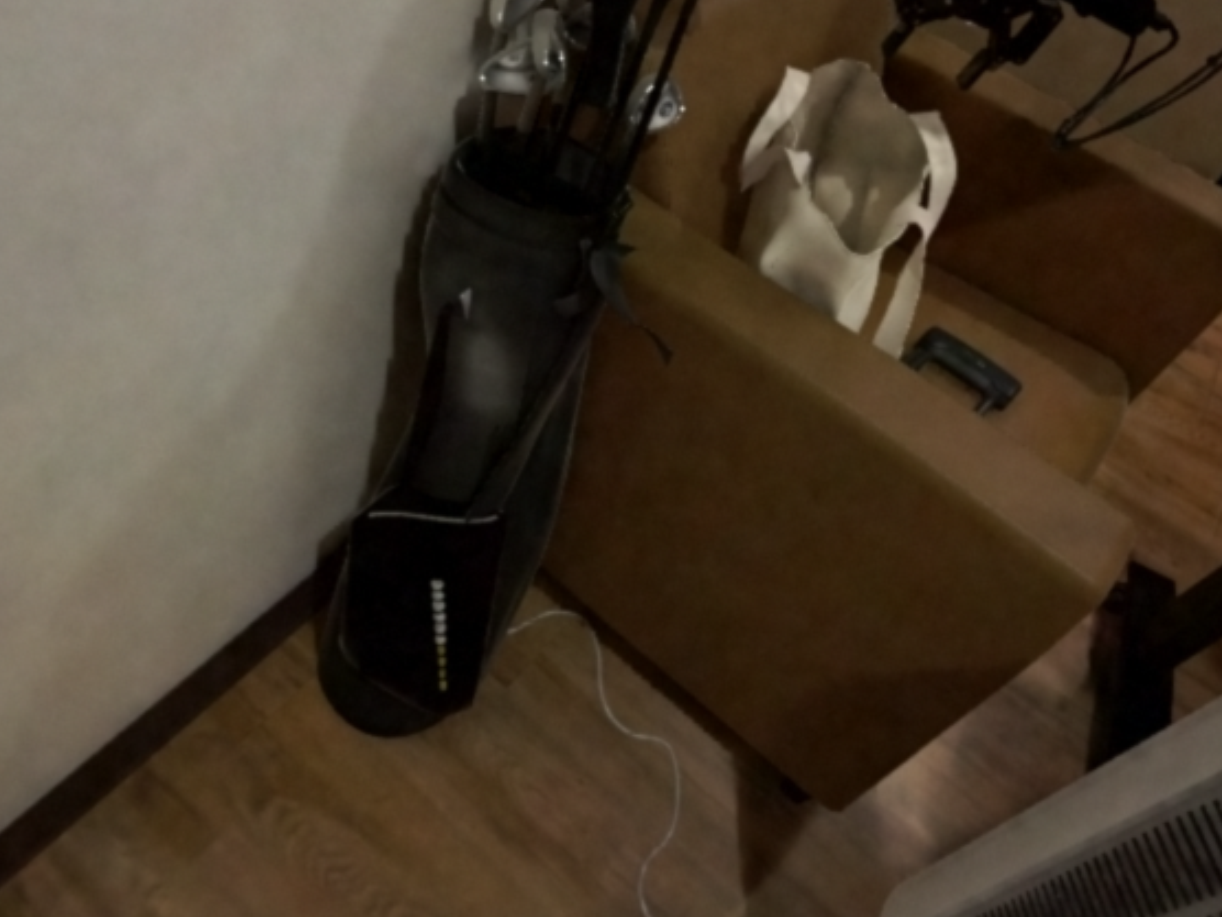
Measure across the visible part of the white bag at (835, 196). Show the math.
Physical size ~ 21.2 cm
Edge pixels: (743, 168), (933, 227)
Apparent size = sqrt((933 - 743)**2 + (227 - 168)**2) = 199 px
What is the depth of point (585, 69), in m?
0.852
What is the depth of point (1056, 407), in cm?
127.2
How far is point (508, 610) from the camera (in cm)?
125.4
